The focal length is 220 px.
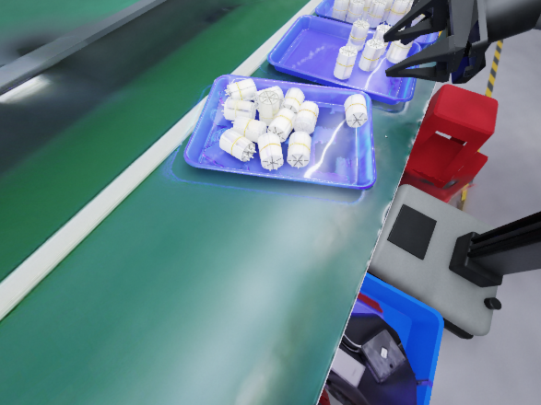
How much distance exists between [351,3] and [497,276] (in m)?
0.990

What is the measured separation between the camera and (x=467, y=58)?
0.306 m

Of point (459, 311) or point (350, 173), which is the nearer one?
point (350, 173)

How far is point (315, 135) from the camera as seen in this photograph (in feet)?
1.446

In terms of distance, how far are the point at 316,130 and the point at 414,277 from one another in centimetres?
73.3

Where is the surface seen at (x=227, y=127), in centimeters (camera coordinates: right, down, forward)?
(-8.8, -15.5, 45.5)

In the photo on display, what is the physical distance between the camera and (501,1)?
0.221 meters

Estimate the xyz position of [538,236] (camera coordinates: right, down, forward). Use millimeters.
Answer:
(710, 87, 561)

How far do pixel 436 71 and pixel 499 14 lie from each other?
7.0 centimetres

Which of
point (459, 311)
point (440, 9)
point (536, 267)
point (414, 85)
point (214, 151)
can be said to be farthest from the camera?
point (459, 311)

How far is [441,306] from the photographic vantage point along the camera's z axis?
79.1cm

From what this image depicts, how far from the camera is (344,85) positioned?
1.562ft

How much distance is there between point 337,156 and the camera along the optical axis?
42.1cm

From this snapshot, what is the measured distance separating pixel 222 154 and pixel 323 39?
0.467 meters

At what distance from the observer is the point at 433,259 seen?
85.7cm

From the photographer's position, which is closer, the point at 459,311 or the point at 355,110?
the point at 355,110

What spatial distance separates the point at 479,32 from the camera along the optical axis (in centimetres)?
22.6

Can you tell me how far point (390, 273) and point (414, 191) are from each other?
41.0 centimetres

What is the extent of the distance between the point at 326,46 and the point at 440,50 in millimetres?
414

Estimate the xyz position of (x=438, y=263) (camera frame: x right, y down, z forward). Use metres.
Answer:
(0.660, 0.238, 0.849)

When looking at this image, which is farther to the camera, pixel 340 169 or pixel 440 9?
pixel 340 169

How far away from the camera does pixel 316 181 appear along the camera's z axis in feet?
1.192

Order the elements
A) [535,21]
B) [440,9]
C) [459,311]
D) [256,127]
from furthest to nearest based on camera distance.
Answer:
[459,311] > [256,127] > [440,9] > [535,21]
